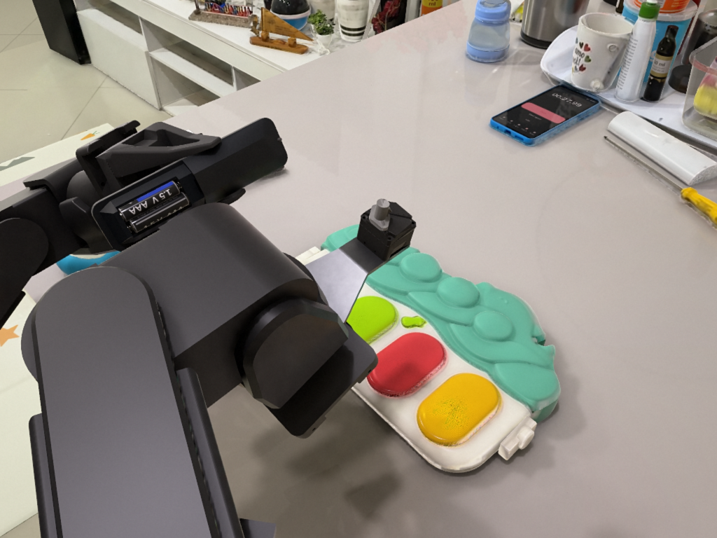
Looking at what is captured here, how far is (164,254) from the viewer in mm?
248

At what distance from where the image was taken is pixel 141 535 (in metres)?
0.174

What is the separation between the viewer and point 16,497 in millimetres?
1272

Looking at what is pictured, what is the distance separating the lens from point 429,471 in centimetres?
48.0

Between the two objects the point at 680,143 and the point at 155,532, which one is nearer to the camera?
the point at 155,532

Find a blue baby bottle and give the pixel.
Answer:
(488,33)

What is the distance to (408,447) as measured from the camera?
0.495 meters

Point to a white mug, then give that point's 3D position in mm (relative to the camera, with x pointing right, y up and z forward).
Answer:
(609, 29), at (395, 377, 937)

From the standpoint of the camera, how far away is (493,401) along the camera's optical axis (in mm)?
491

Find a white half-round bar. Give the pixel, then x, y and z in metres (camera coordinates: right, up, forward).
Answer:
[659,148], at (0.405, 0.161, 0.800)

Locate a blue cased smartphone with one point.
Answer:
[564,105]

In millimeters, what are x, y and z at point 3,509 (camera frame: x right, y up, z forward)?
(-747, -505, 1252)

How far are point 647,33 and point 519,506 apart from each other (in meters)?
0.712

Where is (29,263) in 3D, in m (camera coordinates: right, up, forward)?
(-0.265, 0.005, 0.480)

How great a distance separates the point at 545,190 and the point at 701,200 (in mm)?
179

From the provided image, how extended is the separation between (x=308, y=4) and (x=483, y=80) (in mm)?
1077

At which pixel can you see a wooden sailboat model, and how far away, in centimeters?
(270, 22), 176.8 centimeters

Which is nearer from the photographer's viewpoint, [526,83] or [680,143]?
[680,143]

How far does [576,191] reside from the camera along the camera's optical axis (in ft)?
2.478

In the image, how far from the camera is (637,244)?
2.237 ft

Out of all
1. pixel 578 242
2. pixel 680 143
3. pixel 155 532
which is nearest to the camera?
pixel 155 532

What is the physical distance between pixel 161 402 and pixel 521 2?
120.7 cm
